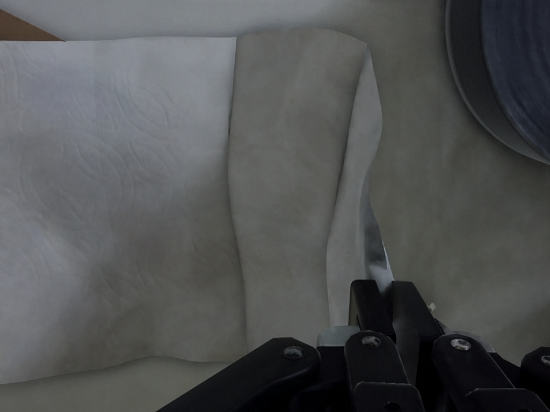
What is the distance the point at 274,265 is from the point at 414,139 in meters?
0.097

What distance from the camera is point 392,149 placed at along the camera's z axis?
27.4 cm

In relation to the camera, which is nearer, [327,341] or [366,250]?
[327,341]

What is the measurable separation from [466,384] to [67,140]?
0.718 feet

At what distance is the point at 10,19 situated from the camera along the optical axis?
25.6cm

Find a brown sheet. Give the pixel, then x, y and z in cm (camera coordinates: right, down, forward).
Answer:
(12, 31), at (-12.7, -8.5, 25.7)

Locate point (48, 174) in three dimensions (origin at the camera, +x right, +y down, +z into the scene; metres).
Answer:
(-0.114, -0.016, 0.266)

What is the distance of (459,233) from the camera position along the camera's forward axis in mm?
286

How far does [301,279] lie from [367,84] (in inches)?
3.76

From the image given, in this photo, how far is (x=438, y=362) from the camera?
119 mm

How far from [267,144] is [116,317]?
0.435 ft

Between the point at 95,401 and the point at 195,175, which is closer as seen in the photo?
the point at 195,175

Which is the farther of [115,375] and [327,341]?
[115,375]

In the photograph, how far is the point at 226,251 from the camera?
0.895 ft

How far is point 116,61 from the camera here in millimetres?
257

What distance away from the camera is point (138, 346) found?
29.7 cm

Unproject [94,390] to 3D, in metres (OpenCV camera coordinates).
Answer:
(-0.106, 0.108, 0.312)

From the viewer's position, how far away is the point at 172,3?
0.256 m
